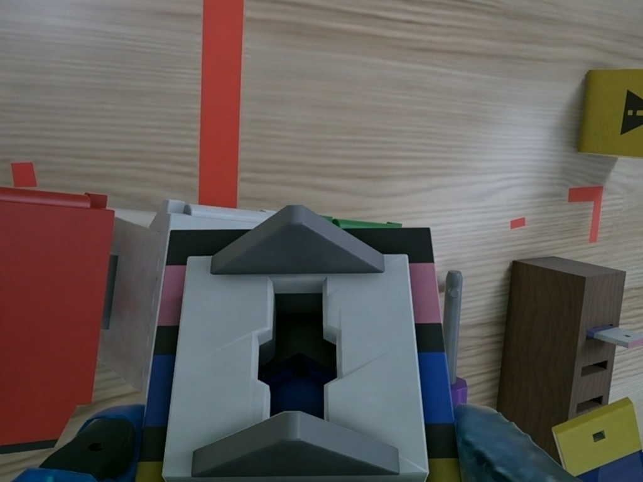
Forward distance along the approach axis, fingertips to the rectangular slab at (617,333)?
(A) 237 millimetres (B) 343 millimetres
(A)
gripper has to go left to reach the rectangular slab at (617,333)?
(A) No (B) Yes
(A)
